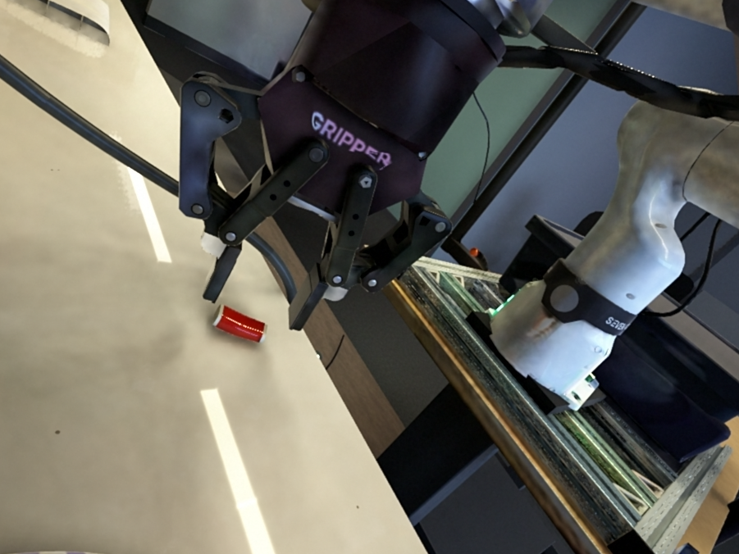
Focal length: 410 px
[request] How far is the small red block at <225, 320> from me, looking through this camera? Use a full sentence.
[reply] The range from the camera to the small red block at <225, 320> is 9 in.
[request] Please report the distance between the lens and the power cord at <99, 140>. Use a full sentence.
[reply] The estimated depth of the power cord at <99, 140> from the camera is 8 in.
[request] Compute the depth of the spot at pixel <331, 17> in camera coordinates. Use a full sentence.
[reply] The image puts the spot at pixel <331, 17> at a depth of 6 in.
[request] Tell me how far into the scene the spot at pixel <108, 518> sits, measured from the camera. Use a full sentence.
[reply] The spot at pixel <108, 518> has a depth from the camera of 5 in.
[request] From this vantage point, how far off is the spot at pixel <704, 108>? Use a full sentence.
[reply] The spot at pixel <704, 108> is at a depth of 7 in.
